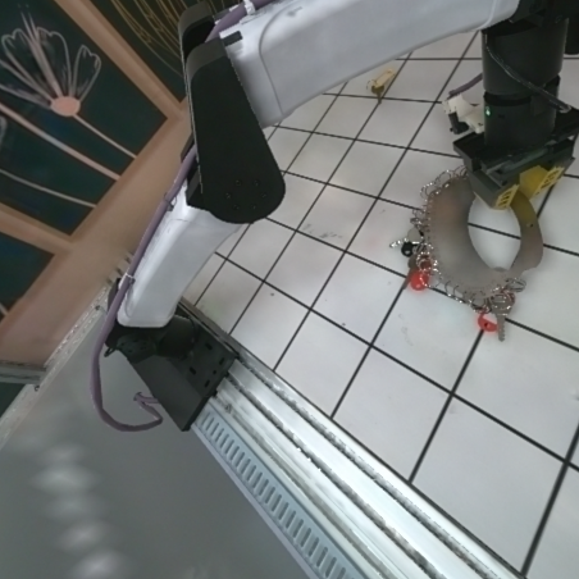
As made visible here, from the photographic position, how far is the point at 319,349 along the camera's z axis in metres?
0.421

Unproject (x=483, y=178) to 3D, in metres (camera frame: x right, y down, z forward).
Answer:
(0.215, -0.124, 0.313)

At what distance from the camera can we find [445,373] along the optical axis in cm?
34.5

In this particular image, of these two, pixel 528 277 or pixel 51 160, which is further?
pixel 51 160

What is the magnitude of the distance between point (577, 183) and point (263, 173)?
0.388 meters

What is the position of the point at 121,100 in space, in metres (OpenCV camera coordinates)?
(-0.315, -0.362, 0.553)

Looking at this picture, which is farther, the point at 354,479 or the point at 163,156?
the point at 163,156

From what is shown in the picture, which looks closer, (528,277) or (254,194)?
(254,194)

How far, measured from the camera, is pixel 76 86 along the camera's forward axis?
50.1 cm

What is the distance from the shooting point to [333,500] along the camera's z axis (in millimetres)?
360

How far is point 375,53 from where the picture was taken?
177 mm

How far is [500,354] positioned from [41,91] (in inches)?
29.55

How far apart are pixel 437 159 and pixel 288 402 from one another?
410 mm

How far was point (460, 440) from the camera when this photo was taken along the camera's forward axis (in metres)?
0.322

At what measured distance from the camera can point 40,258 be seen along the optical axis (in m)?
0.591

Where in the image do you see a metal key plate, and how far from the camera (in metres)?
(463, 255), 0.346 metres

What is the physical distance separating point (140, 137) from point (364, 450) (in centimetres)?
67.1

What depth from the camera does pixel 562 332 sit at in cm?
30.7
